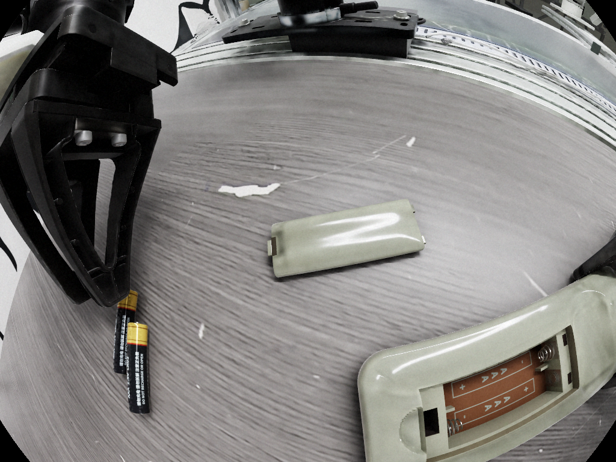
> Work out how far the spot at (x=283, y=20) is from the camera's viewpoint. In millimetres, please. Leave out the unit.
172
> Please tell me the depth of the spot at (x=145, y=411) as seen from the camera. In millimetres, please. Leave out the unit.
73
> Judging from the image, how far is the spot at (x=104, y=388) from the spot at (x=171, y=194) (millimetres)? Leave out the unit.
124
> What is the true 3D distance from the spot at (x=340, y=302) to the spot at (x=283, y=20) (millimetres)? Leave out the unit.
239
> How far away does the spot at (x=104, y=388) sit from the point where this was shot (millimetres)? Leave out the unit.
84
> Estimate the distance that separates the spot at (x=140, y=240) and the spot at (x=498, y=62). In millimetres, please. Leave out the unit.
335
